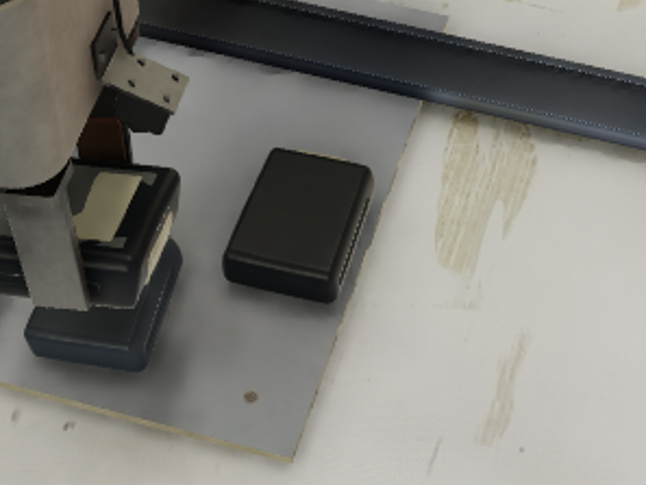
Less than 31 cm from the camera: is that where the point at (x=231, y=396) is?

no

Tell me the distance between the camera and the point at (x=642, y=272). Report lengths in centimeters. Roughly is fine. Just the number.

77

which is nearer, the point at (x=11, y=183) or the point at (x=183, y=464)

point at (x=11, y=183)

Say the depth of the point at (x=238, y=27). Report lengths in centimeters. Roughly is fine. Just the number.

86

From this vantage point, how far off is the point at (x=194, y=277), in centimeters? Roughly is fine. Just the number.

76

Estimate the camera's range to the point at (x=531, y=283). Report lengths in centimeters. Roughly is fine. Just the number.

76

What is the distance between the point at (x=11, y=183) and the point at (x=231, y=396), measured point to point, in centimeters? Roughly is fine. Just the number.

21

